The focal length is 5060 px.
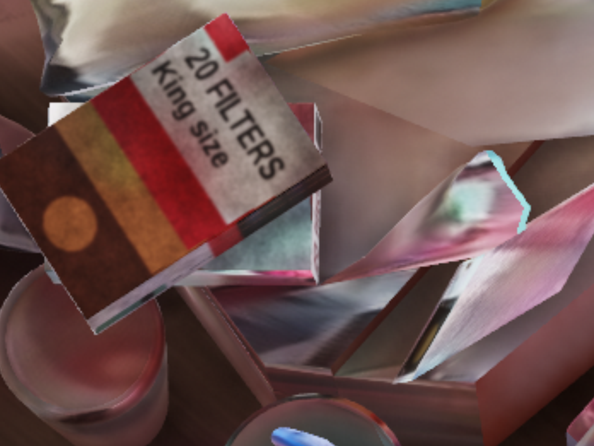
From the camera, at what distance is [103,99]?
1.56 meters

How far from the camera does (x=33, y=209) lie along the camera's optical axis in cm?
155.4

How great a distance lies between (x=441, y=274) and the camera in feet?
5.25

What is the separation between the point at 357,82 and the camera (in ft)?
5.25

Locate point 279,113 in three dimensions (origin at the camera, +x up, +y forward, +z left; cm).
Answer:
(3.4, 155.3, 0.5)

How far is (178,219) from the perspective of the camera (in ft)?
5.08

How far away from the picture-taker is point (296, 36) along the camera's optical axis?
1.59m

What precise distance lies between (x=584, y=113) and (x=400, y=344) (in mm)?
93

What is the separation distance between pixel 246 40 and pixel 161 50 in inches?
1.07

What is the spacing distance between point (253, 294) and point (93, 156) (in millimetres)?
73

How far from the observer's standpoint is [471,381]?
159.3cm

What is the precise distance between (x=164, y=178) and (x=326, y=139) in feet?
0.23

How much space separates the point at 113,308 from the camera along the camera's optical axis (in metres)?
1.55

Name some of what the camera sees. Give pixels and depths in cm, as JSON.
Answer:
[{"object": "cigarette pack", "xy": [297, 229], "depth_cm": 157.0}]

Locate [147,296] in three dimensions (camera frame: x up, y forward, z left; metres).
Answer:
(-0.023, 1.563, 0.046)
